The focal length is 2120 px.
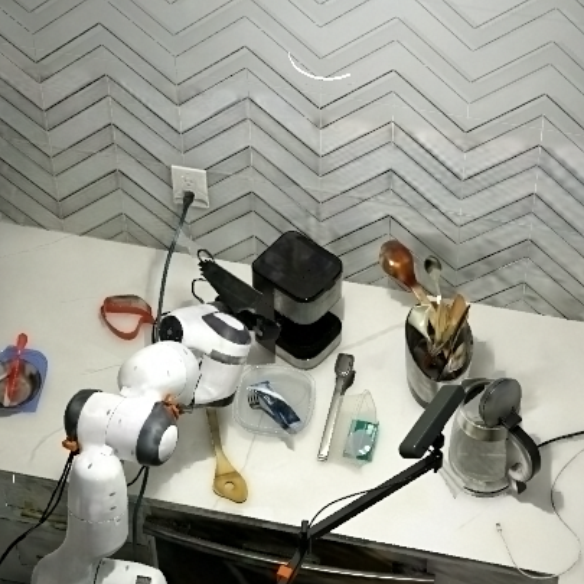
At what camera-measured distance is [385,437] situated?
14.544 ft

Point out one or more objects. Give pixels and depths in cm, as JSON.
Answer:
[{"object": "clear container", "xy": [354, 404], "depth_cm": 436.2}, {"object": "glass kettle", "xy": [482, 465], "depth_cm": 424.7}, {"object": "clear lunchbox", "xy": [253, 420], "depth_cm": 446.3}]

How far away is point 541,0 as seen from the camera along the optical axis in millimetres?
3882

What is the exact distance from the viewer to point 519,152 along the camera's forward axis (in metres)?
4.221

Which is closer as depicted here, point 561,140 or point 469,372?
point 561,140

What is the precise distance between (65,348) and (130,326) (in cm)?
14.9

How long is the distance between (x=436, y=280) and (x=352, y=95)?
47.9cm

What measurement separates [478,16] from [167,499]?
46.69 inches

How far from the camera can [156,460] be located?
3848mm

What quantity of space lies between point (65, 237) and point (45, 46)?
0.607 metres

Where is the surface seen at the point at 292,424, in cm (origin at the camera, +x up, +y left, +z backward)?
(-27.7, 0.0, -443.3)

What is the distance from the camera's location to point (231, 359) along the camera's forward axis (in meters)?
4.186

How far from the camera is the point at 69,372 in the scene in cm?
454.9

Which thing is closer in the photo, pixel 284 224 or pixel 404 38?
pixel 404 38

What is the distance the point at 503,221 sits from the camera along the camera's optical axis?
14.436ft

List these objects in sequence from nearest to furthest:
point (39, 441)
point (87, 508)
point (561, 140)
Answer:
1. point (87, 508)
2. point (561, 140)
3. point (39, 441)

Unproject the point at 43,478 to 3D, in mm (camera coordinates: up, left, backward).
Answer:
(-385, 513, -4389)

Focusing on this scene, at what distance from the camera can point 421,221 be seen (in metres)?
4.462
